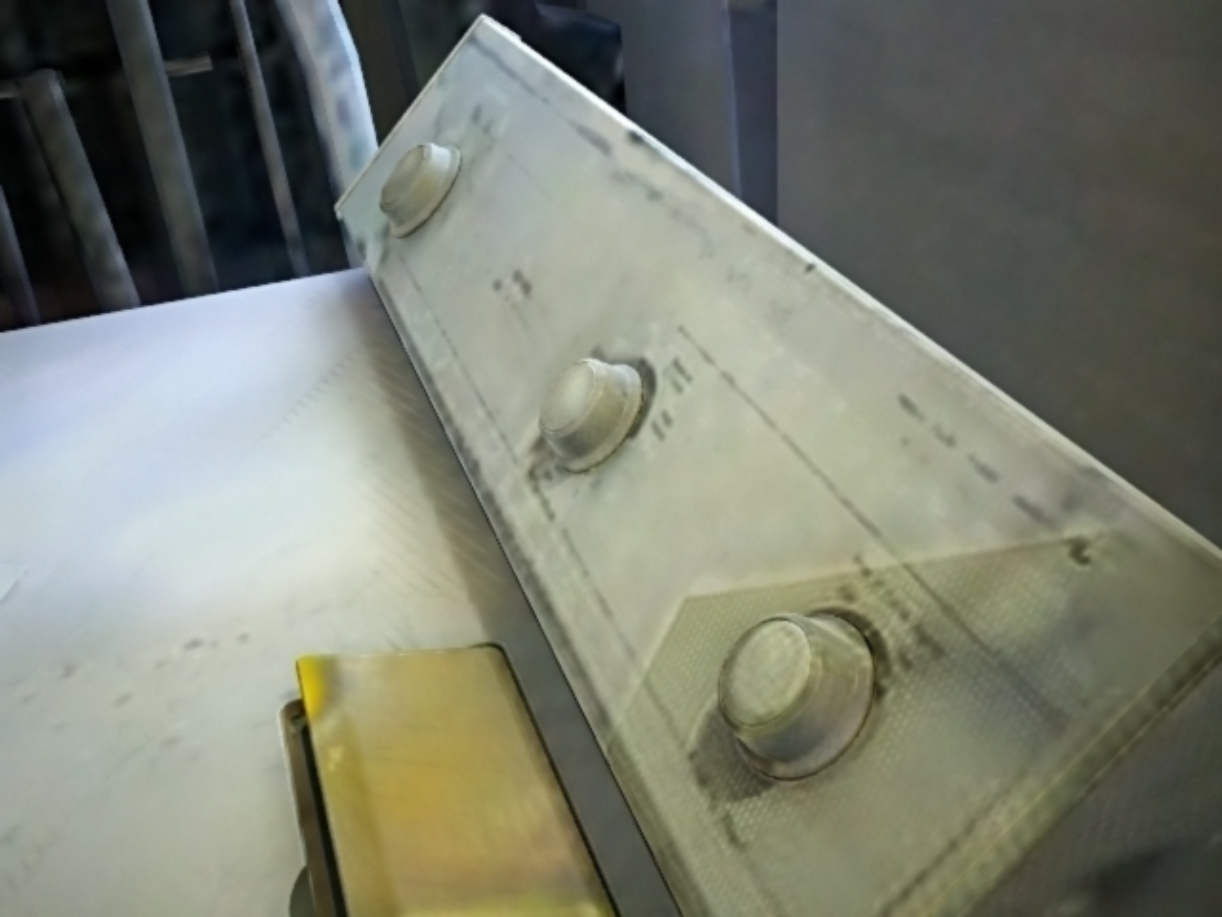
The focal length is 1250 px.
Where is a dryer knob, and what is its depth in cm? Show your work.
Location: (598, 421)
Edges: (552, 446), (631, 367)
Size in the image = √((631 − 552)² + (446 − 367)²) = 112 px
Physical size ≈ 4.6 cm
Distance = focal length × physical size / size in the image = 1250 × 4.6 / 112 = 51.3 cm
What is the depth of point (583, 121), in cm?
66.6
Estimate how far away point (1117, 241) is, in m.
0.744
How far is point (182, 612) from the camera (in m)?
0.588
